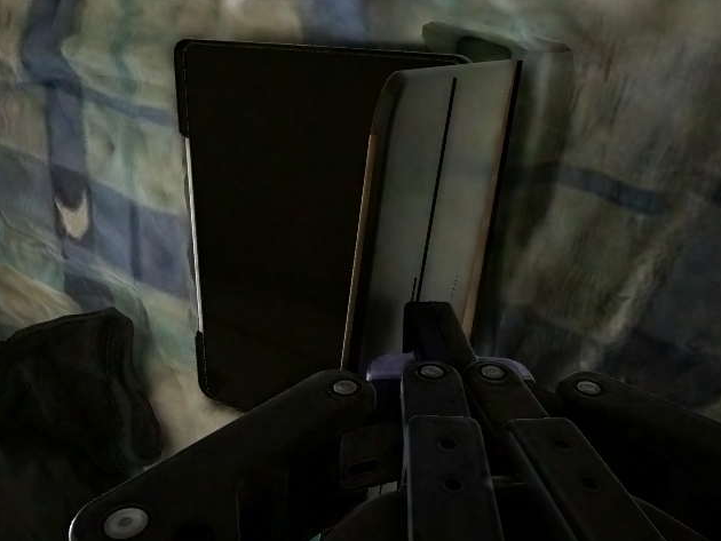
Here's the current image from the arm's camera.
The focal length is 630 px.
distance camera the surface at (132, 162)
51.4 centimeters
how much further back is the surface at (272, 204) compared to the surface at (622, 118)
14.8 centimeters
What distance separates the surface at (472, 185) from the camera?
26.5 centimeters
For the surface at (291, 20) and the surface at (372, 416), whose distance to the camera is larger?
the surface at (291, 20)
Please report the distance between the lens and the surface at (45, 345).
63.4 centimeters
